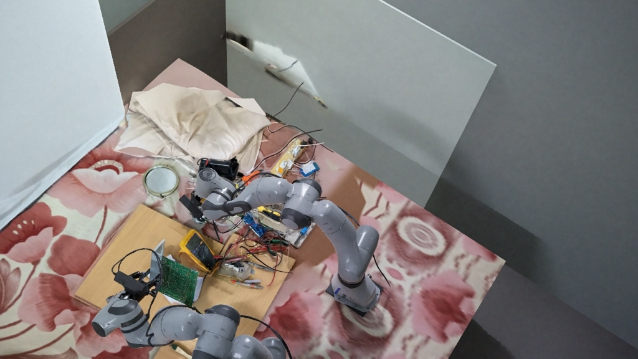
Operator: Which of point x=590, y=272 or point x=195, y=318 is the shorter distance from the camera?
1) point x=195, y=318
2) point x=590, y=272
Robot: 1) point x=195, y=318
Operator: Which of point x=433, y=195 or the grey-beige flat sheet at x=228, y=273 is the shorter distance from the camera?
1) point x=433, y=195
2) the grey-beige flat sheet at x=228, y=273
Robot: 2) the grey-beige flat sheet at x=228, y=273
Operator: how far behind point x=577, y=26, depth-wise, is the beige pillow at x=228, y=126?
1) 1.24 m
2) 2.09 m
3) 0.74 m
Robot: 3) 0.74 m
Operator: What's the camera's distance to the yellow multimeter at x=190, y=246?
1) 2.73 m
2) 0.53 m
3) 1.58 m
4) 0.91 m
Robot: 1) 2.73 m
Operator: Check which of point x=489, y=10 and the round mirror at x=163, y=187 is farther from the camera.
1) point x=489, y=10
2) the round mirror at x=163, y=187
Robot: 2) the round mirror at x=163, y=187
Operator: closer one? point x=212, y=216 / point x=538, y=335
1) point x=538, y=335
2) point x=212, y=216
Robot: 2) point x=212, y=216
